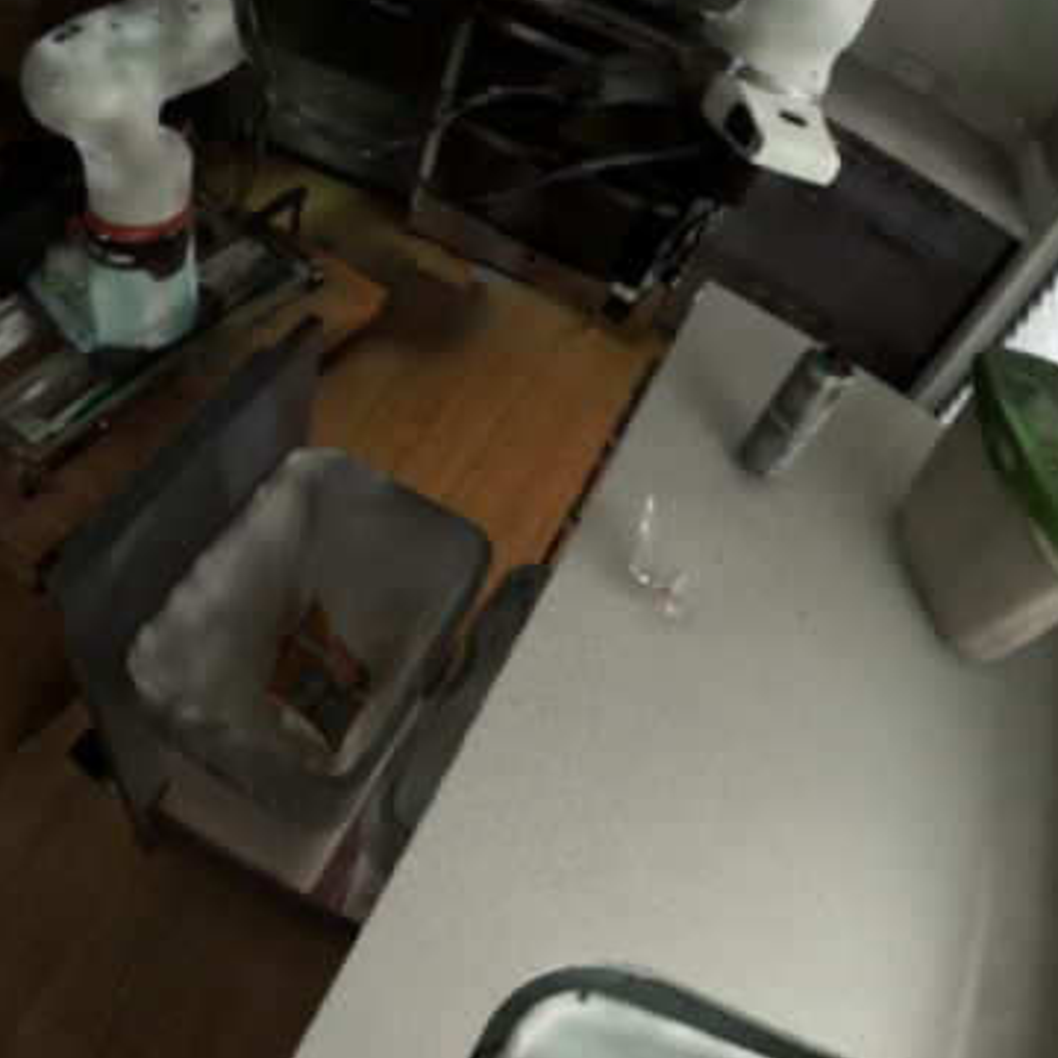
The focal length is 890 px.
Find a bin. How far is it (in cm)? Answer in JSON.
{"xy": [242, 592], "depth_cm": 101.4}
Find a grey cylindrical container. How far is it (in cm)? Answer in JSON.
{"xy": [815, 389], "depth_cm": 75.6}
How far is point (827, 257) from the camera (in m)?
1.979
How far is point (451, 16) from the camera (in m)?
1.878
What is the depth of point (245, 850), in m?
1.160
